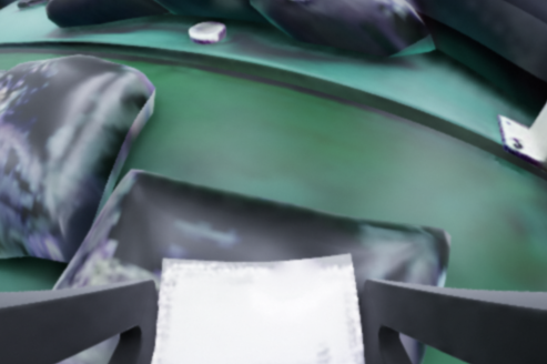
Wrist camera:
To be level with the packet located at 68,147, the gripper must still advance 0.07 meters.
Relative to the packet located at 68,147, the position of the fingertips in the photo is lower.
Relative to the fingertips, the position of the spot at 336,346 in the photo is lower.
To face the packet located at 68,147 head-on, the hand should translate 0.10 meters left and 0.04 meters up.
